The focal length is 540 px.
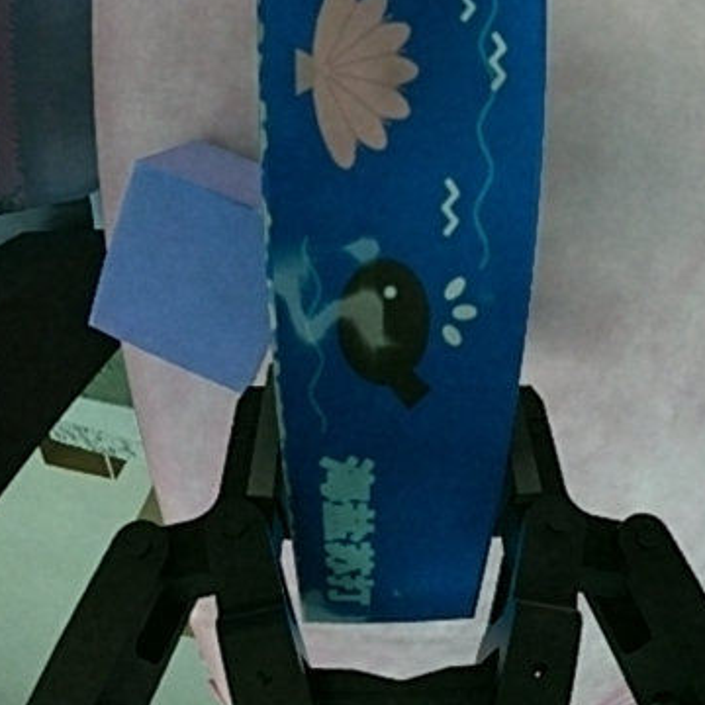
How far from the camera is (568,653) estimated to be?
73 millimetres

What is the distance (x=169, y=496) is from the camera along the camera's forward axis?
0.327 meters

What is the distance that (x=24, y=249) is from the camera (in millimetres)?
516

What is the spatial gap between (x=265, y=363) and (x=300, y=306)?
0.193 metres

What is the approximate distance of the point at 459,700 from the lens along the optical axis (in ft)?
0.243

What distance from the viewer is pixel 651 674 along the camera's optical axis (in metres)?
0.081

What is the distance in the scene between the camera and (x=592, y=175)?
0.743ft

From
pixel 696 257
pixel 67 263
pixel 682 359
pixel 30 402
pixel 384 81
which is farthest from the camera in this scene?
pixel 67 263

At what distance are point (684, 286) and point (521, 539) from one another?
226 millimetres

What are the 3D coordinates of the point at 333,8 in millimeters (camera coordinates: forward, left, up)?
(66, 3, 49)

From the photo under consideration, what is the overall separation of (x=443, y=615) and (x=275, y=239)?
4.04 inches

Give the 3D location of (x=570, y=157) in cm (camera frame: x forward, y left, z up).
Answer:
(22.3, -10.1, 8.9)

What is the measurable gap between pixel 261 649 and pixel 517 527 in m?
0.054

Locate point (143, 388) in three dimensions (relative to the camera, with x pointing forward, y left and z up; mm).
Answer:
(289, 117, -22)

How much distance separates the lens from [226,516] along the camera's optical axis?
0.315 ft

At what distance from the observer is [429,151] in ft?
0.249

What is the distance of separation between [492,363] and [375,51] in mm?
55

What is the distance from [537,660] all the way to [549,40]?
0.232m

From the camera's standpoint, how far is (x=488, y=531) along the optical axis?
112 mm

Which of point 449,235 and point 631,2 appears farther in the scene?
point 631,2

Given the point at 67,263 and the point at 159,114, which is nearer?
the point at 159,114

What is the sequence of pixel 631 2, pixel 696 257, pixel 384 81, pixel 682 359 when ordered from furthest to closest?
pixel 682 359
pixel 696 257
pixel 631 2
pixel 384 81

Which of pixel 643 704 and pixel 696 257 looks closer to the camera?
pixel 643 704
